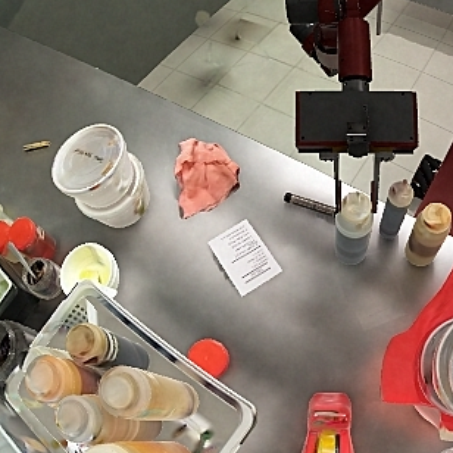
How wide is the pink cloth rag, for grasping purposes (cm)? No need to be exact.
~12 centimeters

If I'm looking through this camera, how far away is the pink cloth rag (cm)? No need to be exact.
~75 centimeters

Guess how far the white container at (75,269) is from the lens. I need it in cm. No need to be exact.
~68 centimeters

